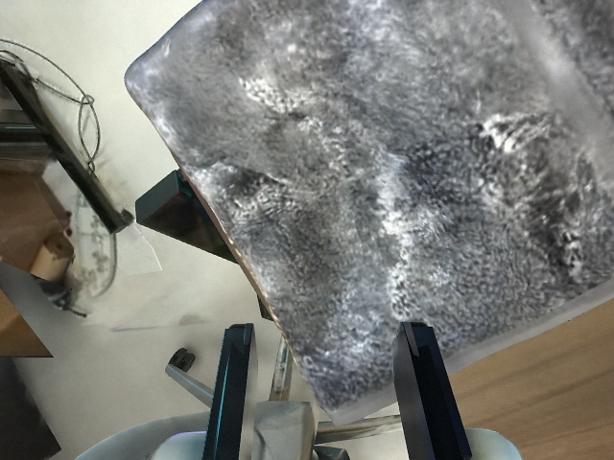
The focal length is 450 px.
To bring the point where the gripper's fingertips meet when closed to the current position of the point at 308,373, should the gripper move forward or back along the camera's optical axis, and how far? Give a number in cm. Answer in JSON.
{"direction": "forward", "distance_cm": 5.7}

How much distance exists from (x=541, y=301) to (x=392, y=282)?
5.0cm

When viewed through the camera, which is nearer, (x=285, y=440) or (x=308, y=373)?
(x=308, y=373)

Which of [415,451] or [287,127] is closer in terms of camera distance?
[415,451]

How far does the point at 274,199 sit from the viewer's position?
178mm

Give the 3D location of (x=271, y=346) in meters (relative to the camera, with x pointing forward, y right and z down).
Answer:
(1.187, -0.093, 0.308)

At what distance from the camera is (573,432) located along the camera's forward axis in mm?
304

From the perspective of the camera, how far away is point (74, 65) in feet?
3.93

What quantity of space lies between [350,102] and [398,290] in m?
0.07

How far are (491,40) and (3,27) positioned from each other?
59.58 inches

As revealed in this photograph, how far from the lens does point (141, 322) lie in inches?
51.28

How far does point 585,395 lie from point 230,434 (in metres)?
0.29

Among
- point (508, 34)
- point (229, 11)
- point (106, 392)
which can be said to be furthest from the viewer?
point (106, 392)

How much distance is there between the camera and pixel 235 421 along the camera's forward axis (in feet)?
0.30

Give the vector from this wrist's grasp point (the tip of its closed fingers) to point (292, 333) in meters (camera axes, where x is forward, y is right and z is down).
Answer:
(0.060, -0.011, 0.012)

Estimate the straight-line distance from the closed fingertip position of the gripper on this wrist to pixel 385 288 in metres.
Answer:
0.06

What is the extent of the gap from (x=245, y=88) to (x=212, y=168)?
33 mm

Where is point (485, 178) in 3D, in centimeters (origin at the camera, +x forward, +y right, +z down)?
(14.6, 5.8, -1.7)

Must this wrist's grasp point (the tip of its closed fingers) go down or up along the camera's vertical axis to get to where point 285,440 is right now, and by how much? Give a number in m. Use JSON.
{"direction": "down", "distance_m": 0.276}

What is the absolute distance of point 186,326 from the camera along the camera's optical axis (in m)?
1.26

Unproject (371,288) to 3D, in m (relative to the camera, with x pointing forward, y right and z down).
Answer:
(0.173, 0.025, 0.023)

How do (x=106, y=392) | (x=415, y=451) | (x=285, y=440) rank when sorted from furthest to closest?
(x=106, y=392), (x=285, y=440), (x=415, y=451)

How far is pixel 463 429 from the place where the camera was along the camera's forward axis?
0.09 meters

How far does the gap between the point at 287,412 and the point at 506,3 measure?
26.57 inches

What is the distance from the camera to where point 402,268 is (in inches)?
6.69

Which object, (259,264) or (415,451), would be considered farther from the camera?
(259,264)

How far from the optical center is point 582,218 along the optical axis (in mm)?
147
